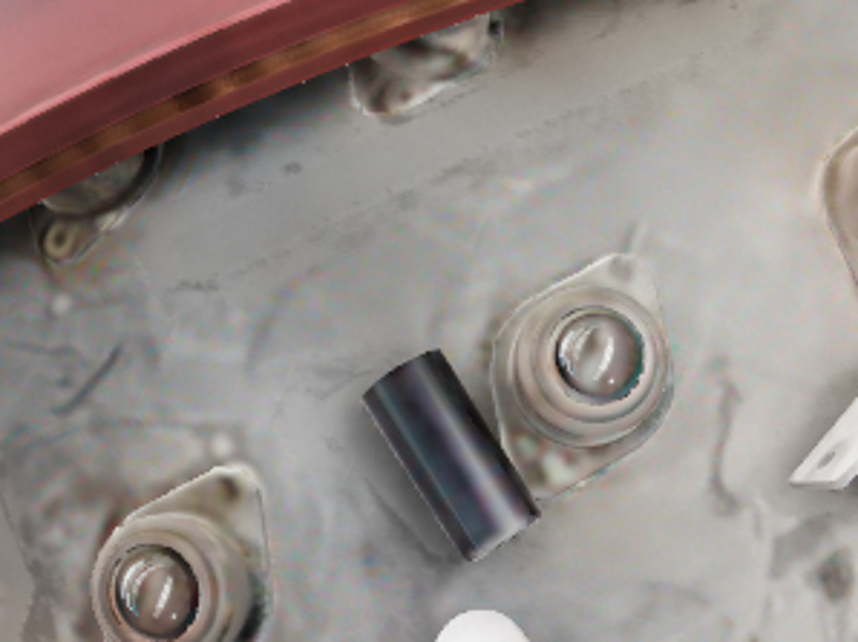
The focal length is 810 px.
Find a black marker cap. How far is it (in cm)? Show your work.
Pixel: (413, 413)
Opposite edges: (397, 369), (506, 542)
Size in the image = √((506 - 397)² + (542 - 369)²) = 204 px
Actual size ≈ 3.1 cm
Depth = focal length × actual size / size in the image = 810 × 3.1 / 204 = 12.3 cm
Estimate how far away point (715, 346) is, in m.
0.141
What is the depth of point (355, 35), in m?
0.128
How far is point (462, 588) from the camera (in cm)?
13.1
